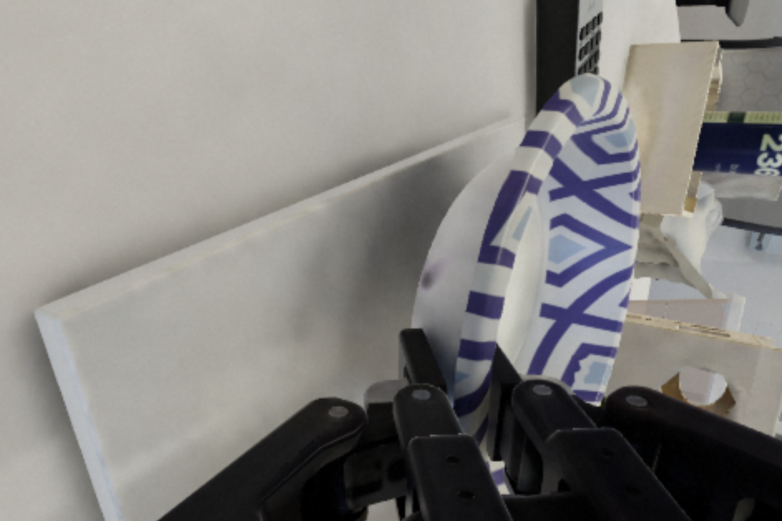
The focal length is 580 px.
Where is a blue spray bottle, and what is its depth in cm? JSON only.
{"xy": [761, 153], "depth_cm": 46.6}
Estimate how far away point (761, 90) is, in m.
0.557
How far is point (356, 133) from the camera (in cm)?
17.2
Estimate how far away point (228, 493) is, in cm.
9.4
